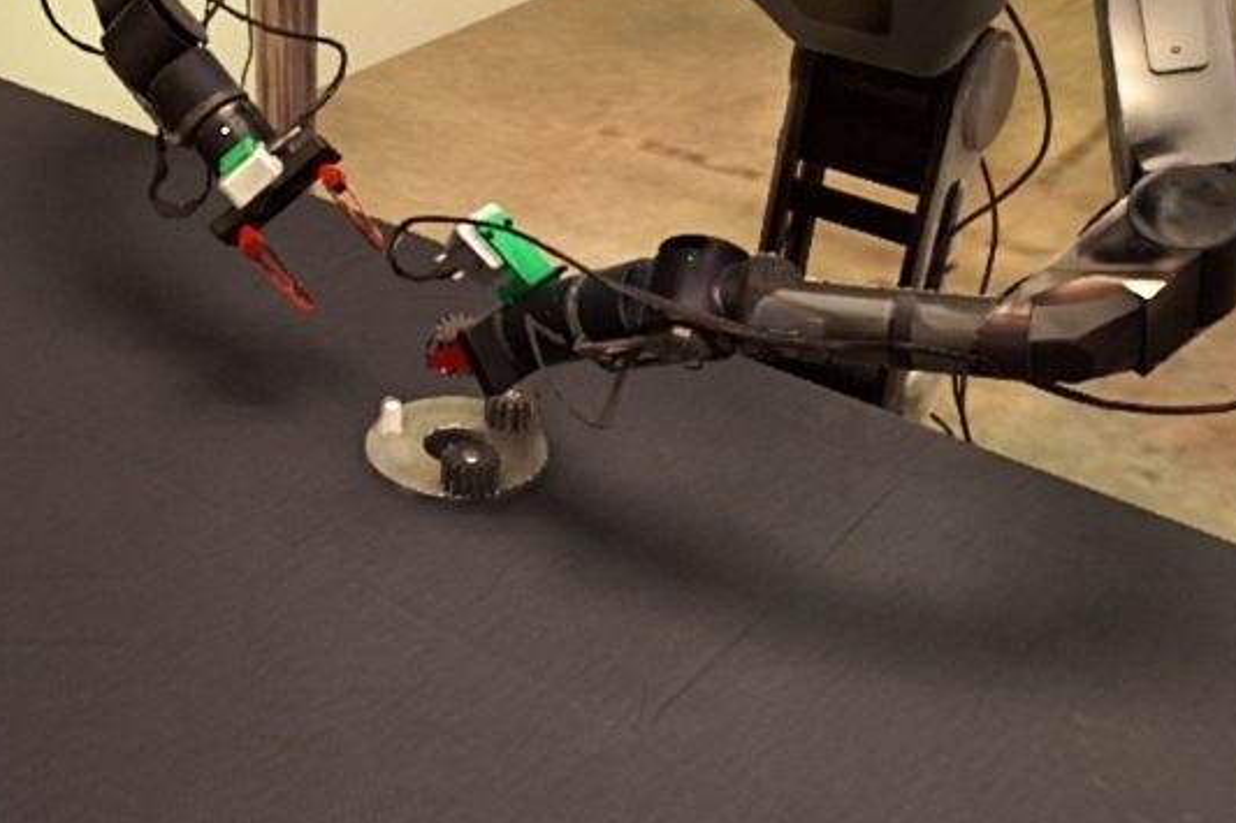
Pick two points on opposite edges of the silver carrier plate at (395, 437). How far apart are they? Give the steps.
True span ≈ 13.5 cm
Edge pixels: (366, 450), (546, 450)
Span in the image = 546 - 366 = 180 px
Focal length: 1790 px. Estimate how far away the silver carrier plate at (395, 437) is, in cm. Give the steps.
Distance from the camera = focal length * true span / span in the image = 1790 * 13.5 / 180 = 134.2 cm
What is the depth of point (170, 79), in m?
1.335
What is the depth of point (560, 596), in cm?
120.0
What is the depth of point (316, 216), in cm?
170.6
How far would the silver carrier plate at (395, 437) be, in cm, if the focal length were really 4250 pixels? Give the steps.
Distance from the camera = focal length * true span / span in the image = 4250 * 13.5 / 180 = 318.8 cm
